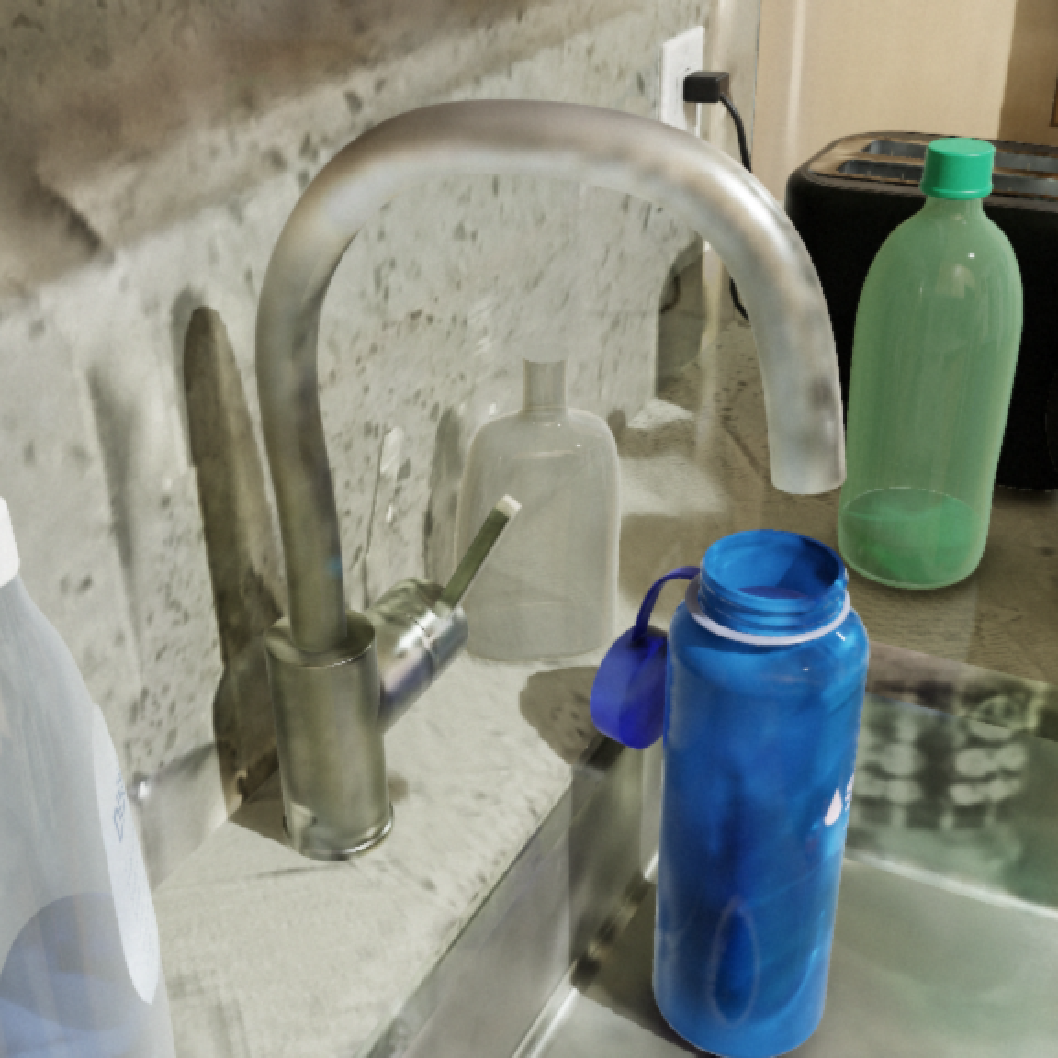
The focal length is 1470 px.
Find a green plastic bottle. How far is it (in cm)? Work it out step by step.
Location: (948, 375)
Edge pixels: (905, 587), (954, 200)
Span in the image = sqrt((954 - 905)^2 + (587 - 200)^2) = 390 px
Physical span ≈ 22.3 cm
Depth = focal length * physical span / span in the image = 1470 * 22.3 / 390 = 84.1 cm
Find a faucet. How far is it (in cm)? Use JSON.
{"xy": [322, 754], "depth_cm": 66.3}
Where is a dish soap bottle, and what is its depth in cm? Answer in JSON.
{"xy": [68, 845], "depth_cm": 46.2}
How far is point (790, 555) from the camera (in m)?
0.699
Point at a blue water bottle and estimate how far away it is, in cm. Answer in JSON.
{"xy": [770, 866], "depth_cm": 69.9}
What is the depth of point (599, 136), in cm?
48.1
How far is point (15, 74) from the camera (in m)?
0.505
